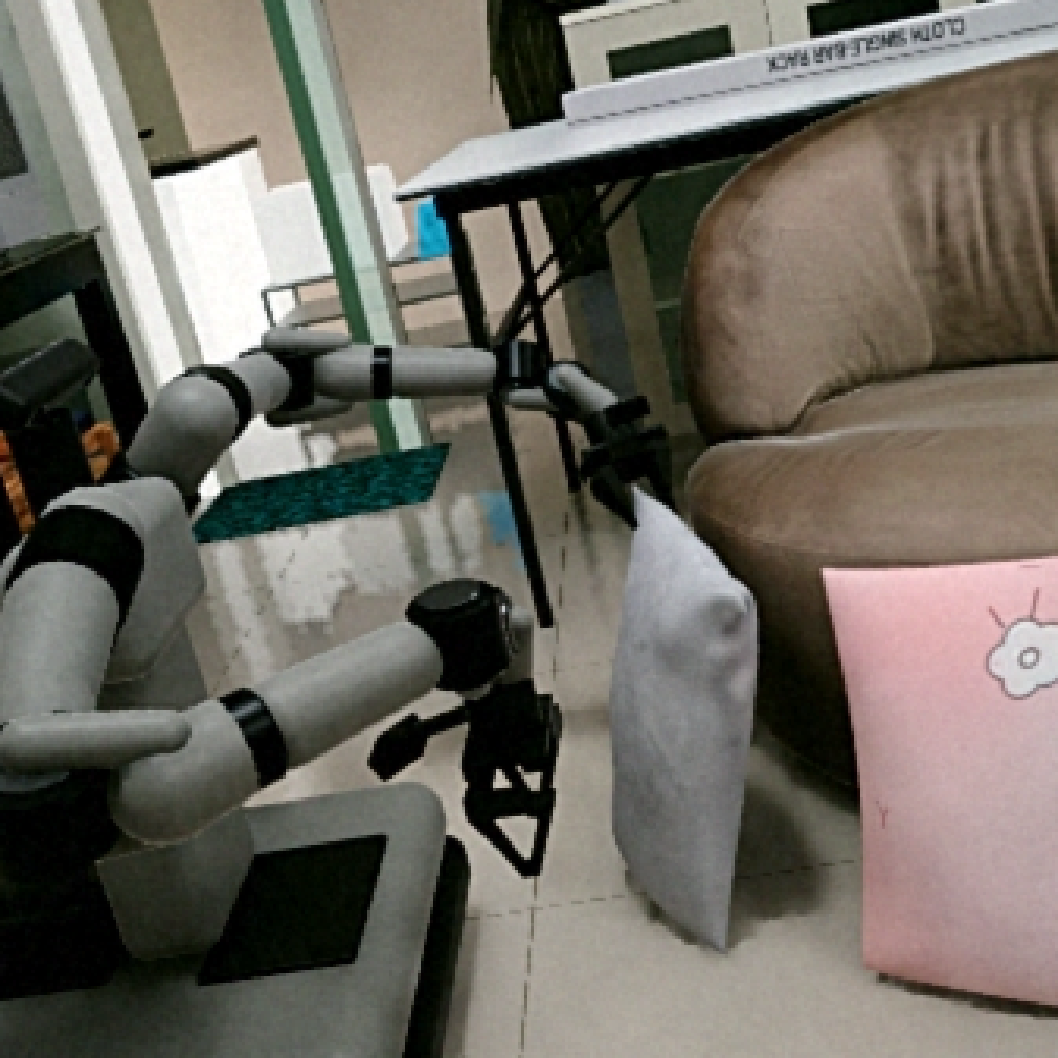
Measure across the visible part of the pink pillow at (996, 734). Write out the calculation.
Real size ≈ 39.3 cm
Opposite edges: (980, 565), (1022, 1000)
Size in the image = sqrt((1022 - 980)^2 + (1000 - 565)^2) = 437 px
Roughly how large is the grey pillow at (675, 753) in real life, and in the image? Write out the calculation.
Real size ≈ 39.6 cm
Opposite edges: (659, 906), (699, 539)
Size in the image = sqrt((699 - 659)^2 + (906 - 539)^2) = 369 px
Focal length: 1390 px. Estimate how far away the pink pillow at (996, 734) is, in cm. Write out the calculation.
Depth = focal length * real size / size in the image = 1390 * 39.3 / 437 = 125.0 cm
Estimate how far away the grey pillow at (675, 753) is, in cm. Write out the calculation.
Depth = focal length * real size / size in the image = 1390 * 39.6 / 369 = 149.2 cm
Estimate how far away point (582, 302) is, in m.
3.332
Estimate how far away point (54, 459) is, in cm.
118.9
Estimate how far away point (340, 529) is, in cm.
306.1
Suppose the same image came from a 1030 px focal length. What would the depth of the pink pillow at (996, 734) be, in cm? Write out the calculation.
Depth = focal length * real size / size in the image = 1030 * 39.3 / 437 = 92.6 cm
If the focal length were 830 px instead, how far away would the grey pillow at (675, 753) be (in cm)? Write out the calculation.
Depth = focal length * real size / size in the image = 830 * 39.6 / 369 = 89.1 cm
